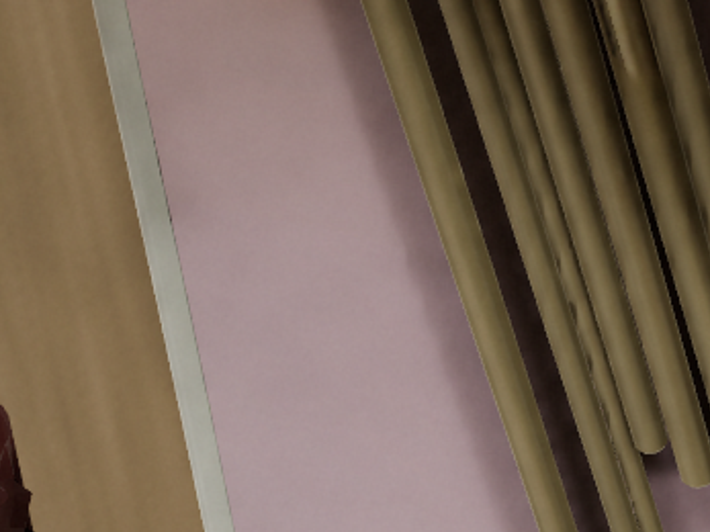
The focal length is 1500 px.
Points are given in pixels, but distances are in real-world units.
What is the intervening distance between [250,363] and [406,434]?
0.021 meters

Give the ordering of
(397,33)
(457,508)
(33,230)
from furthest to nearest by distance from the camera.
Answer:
(33,230) > (457,508) > (397,33)

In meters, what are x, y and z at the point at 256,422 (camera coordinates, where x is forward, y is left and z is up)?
(0.188, 0.012, -0.019)

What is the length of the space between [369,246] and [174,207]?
0.024 meters

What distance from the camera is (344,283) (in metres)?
0.182

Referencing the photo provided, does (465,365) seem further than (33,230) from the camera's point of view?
No

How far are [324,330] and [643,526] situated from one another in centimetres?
4.7

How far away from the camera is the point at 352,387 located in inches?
7.31

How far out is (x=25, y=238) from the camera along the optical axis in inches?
18.71

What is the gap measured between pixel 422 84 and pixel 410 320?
0.100 ft

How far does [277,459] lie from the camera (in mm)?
189

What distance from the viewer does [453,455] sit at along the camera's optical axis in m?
0.188

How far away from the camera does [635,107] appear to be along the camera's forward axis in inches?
6.59

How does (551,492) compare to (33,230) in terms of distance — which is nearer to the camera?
(551,492)

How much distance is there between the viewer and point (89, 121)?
462 mm

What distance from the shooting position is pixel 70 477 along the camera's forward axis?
501 millimetres

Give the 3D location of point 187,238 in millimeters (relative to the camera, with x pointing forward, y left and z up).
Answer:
(181, 20, 3)
